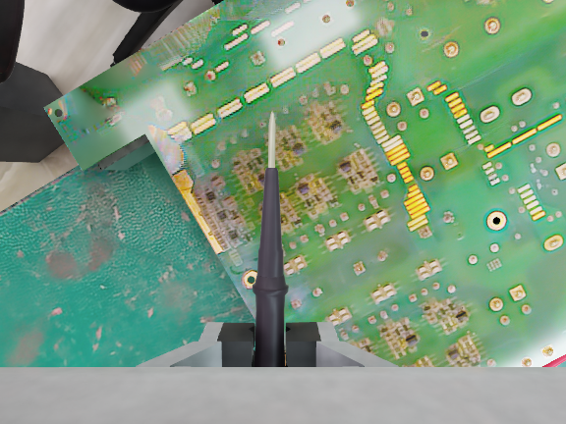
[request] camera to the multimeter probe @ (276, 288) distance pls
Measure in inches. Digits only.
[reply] 4.6
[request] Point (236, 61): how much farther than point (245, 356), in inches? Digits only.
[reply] 2.0
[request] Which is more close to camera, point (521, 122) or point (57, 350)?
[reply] point (521, 122)
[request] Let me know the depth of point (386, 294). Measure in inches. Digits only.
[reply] 6.9
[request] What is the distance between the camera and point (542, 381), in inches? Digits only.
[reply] 2.9
